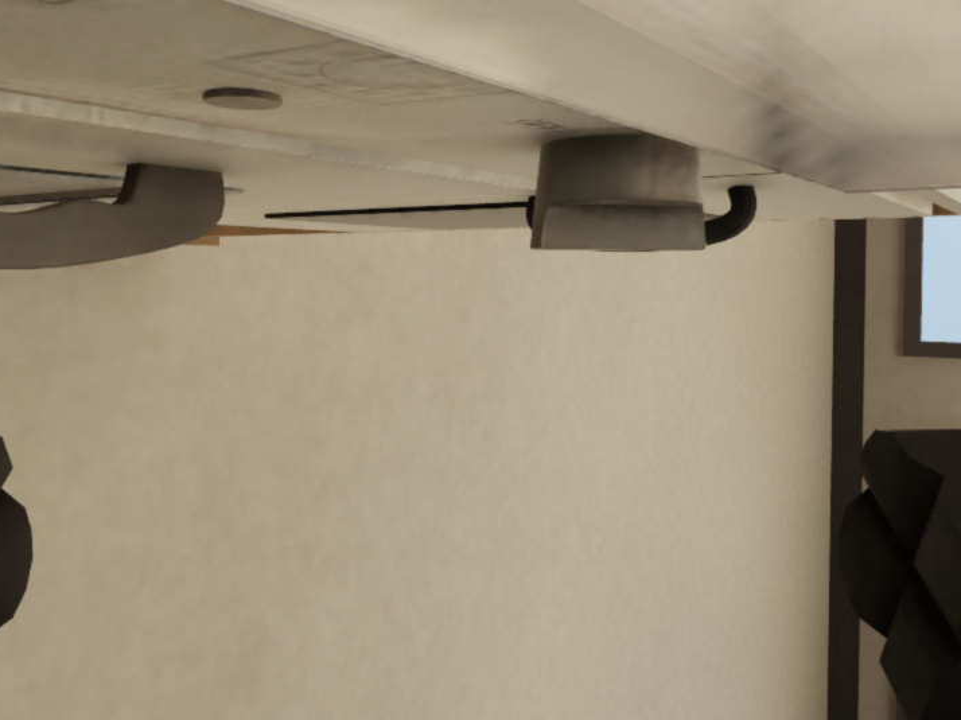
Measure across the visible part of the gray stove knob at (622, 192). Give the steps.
Physical size ≈ 3.8 cm
Endpoints: (535, 192), (702, 192)
Size in the image = 702 - 535 = 167 px
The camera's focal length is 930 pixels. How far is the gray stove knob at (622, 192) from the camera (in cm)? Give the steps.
Distance from the camera = focal length × physical size / size in the image = 930 × 3.8 / 167 = 21.2 cm
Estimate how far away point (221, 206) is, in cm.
26.1
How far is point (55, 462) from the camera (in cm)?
78.3
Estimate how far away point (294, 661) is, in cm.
102.8
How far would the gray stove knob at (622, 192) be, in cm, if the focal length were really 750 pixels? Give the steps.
Distance from the camera = focal length × physical size / size in the image = 750 × 3.8 / 167 = 17.1 cm
